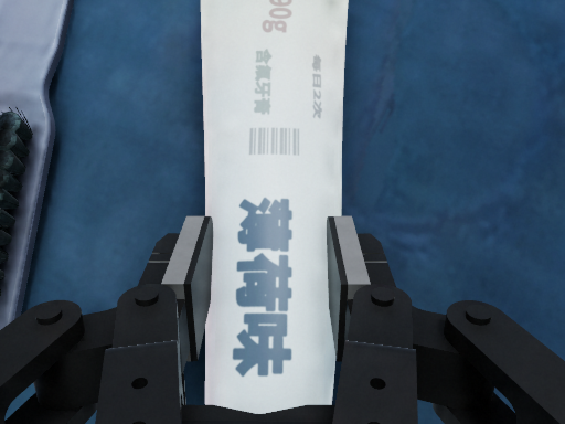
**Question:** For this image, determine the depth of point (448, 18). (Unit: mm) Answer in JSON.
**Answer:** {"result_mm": 209}

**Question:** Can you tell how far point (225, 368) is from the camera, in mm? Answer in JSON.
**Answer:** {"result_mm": 142}

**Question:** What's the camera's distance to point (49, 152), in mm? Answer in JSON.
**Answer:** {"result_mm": 188}

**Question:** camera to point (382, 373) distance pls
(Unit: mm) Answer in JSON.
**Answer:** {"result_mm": 87}

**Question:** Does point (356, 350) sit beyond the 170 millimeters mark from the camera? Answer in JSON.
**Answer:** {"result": false}

